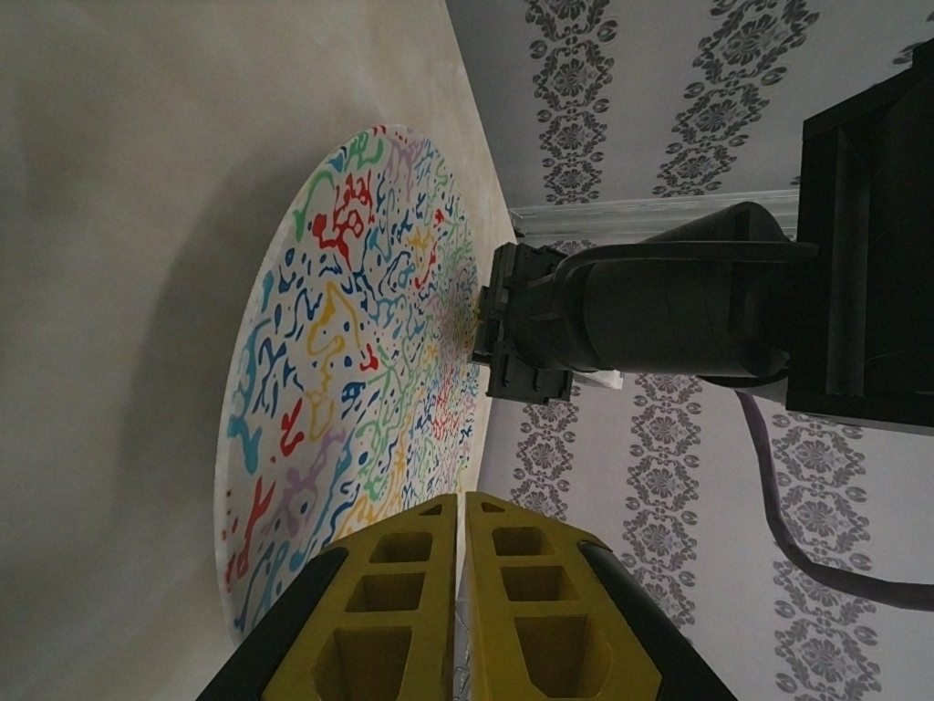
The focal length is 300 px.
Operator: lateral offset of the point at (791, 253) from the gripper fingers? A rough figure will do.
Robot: Should be 3 inches to the right.
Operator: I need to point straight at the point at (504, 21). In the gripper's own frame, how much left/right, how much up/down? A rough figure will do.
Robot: Move 1 inch to the right and 10 inches up.
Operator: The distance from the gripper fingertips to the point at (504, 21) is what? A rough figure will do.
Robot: Approximately 14 inches.
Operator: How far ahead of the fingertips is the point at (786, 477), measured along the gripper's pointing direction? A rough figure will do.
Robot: 7 inches ahead.
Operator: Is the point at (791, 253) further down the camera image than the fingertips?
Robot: No.
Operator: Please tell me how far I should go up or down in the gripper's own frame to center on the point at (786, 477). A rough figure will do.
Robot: The up/down offset of the point at (786, 477) from the tool axis, in the end effector's frame, is 6 inches down.
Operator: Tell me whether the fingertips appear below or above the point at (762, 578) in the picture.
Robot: The fingertips appear above the point at (762, 578) in the picture.
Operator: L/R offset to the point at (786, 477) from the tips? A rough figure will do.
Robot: Probably 13 inches to the right.
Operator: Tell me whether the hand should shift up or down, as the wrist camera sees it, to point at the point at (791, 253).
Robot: Shift up.
